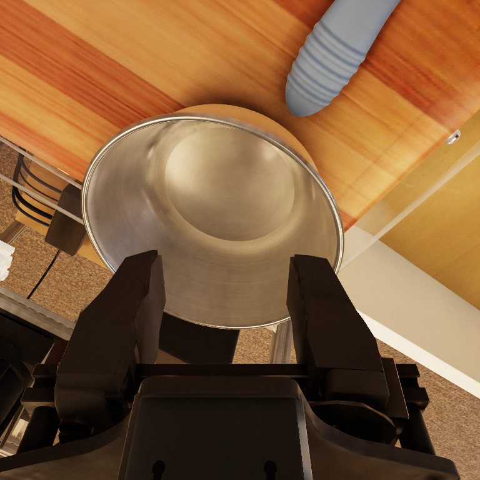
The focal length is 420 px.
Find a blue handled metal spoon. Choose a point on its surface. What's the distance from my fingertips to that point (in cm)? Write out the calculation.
Where the fingertips would meet: at (229, 277), depth ≈ 14.2 cm
Blue handled metal spoon: at (320, 55), depth ≈ 16.0 cm
Forward = object depth - fingertip depth = 16.0 - 14.2 = 1.8 cm
Right of the fingertips ≈ 3.4 cm
Down from the fingertips ≈ -8.2 cm
Total distance = sqrt(forward^2 + right^2 + down^2) = sqrt(1.8^2 + 3.4^2 + (-8.2)^2) = 9.1 cm
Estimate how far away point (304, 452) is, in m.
0.063
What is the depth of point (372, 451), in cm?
8.3
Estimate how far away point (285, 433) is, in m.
0.064
